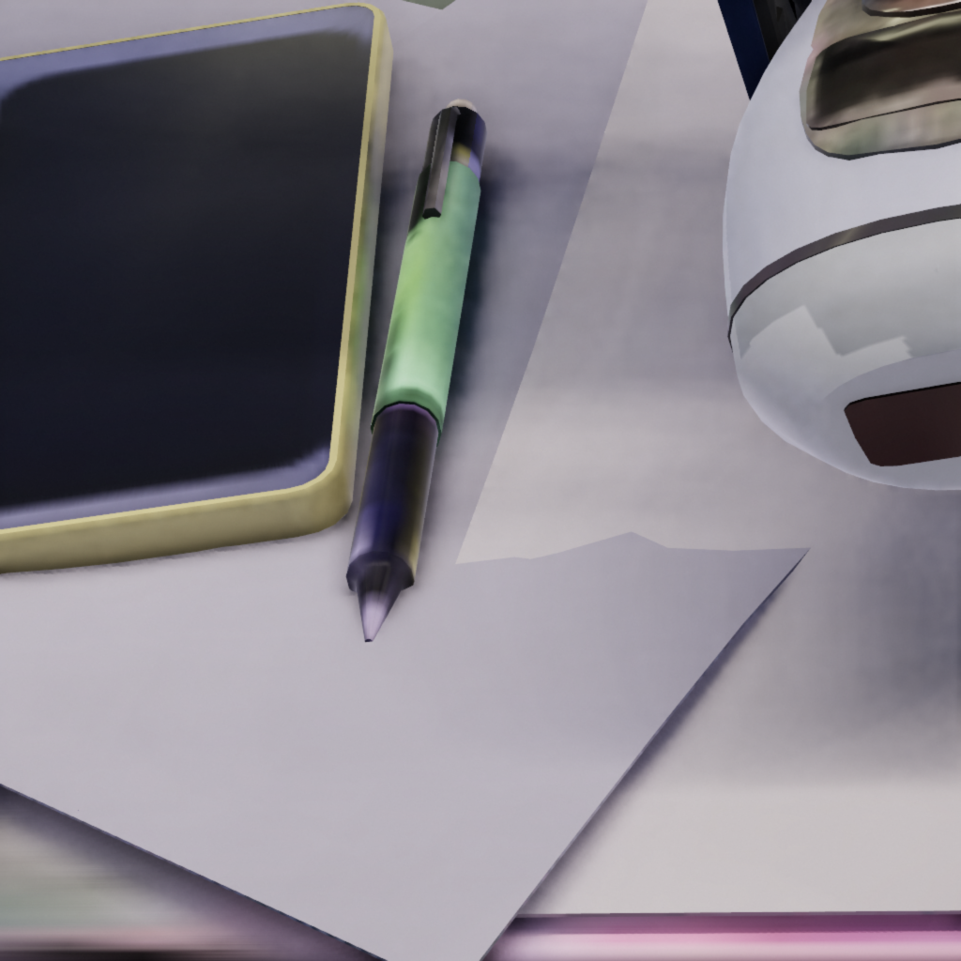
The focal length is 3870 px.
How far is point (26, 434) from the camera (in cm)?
60.5
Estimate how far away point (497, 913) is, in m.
0.489
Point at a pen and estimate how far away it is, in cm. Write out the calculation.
Position in the image: (417, 330)
Opposite edges: (382, 364), (450, 377)
Size in pixels = sqrt((450 - 382)**2 + (377 - 364)**2) = 69 px
True size ~ 1.1 cm
Depth = focal length * true size / size in pixels = 3870 * 1.1 / 69 = 61.7 cm
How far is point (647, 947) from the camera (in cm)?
49.1
